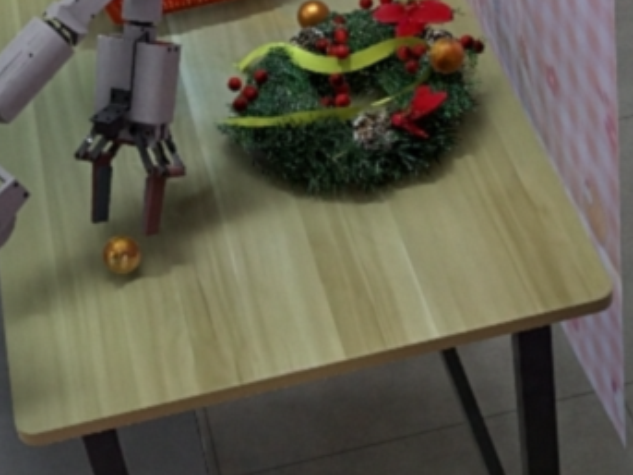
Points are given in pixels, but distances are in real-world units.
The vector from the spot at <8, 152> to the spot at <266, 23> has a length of 0.36 m.
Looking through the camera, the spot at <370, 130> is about 1.91 m away.
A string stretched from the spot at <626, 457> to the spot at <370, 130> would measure 0.88 m.
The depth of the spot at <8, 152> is 2.07 m.
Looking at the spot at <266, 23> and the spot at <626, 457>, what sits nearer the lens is the spot at <266, 23>.
